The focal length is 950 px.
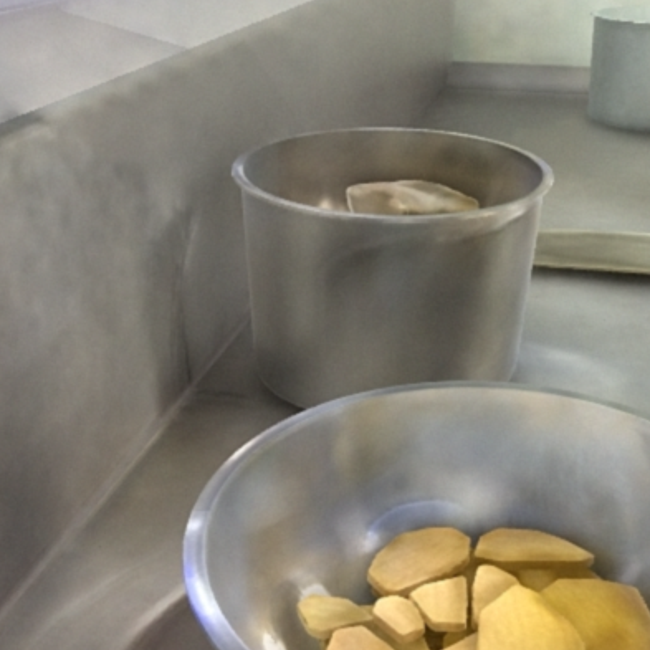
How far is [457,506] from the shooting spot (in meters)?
0.35

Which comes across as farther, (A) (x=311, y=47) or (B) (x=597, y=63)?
(B) (x=597, y=63)

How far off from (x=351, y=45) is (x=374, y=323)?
383mm

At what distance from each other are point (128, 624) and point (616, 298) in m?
0.38

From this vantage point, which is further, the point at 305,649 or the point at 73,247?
the point at 73,247

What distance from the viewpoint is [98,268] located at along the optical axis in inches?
15.53

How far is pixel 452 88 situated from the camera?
1.21 m

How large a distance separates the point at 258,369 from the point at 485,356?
0.12 m

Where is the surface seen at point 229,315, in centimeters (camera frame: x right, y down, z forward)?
(-5.4, -0.5, 54.3)

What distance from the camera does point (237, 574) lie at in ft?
0.94

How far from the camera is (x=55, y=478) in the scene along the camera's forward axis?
0.37 m

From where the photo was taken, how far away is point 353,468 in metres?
0.34

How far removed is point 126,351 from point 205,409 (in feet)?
0.23

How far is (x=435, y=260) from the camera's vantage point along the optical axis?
42.1 centimetres

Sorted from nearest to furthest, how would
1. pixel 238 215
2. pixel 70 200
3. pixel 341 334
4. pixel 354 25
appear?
pixel 70 200
pixel 341 334
pixel 238 215
pixel 354 25

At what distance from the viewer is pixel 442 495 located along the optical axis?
34.6 cm

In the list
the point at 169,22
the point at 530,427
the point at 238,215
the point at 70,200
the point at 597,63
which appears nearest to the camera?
the point at 530,427

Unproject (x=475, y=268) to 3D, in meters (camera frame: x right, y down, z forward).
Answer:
(0.068, -0.025, 0.430)

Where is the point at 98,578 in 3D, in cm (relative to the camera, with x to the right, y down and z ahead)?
(-8.6, 9.6, 36.2)

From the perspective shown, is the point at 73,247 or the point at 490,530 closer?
the point at 490,530

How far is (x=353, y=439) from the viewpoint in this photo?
335 millimetres

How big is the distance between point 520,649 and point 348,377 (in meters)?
0.20

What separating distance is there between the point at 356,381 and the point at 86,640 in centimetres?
17.5
